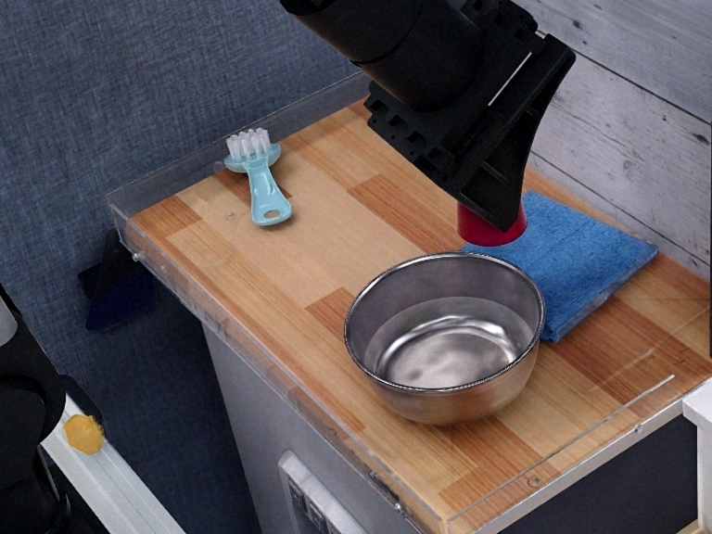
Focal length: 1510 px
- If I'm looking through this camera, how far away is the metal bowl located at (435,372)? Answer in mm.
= 894
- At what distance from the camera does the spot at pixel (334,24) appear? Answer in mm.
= 742
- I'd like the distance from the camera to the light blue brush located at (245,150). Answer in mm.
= 1064
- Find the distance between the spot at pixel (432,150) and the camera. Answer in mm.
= 796
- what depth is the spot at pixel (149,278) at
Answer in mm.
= 1134
